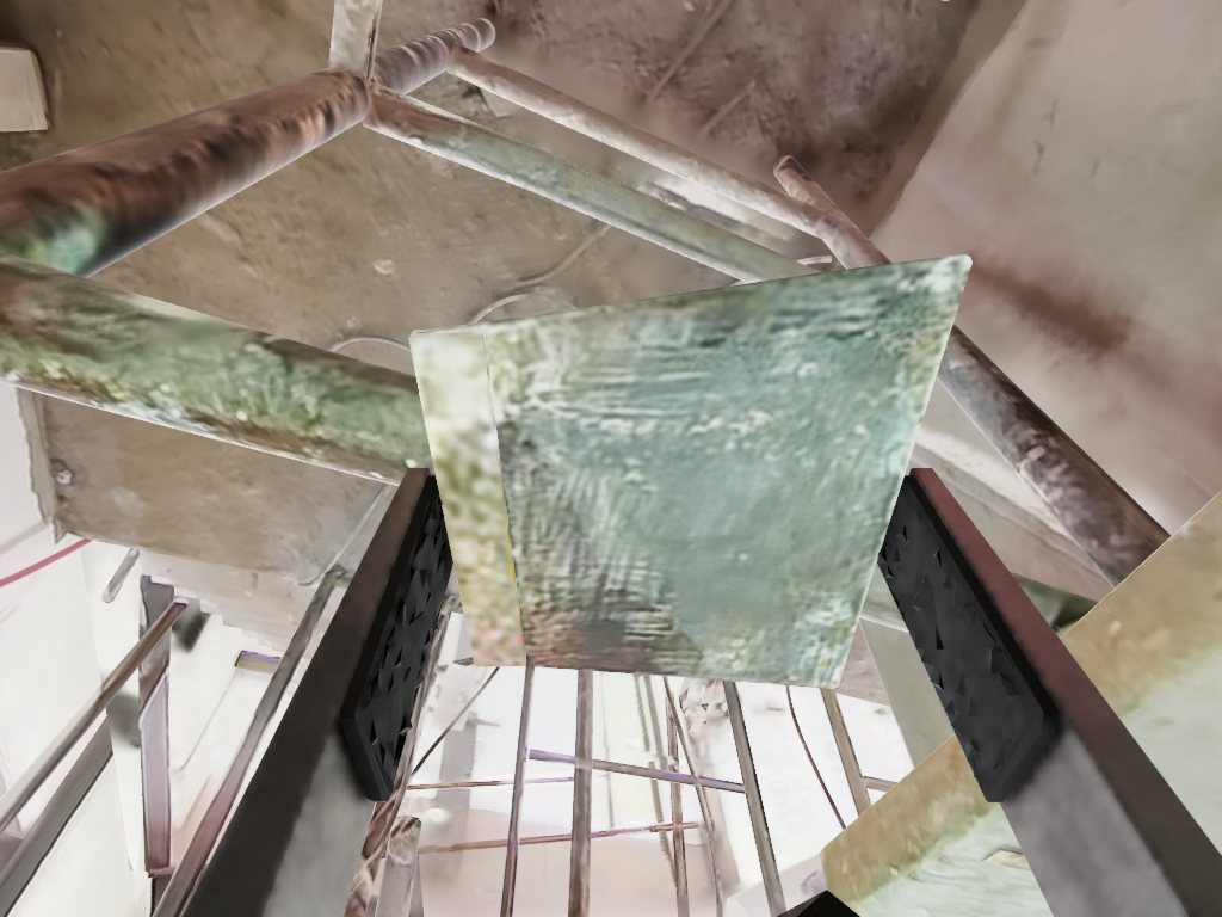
Input: If you measured from the camera, would the weathered teal-green plate or the green scaffold pipe at (90, 362) be closer?
Output: the weathered teal-green plate
Input: Any idea how wide the weathered teal-green plate is? Answer in millimeters.
Output: around 88 mm
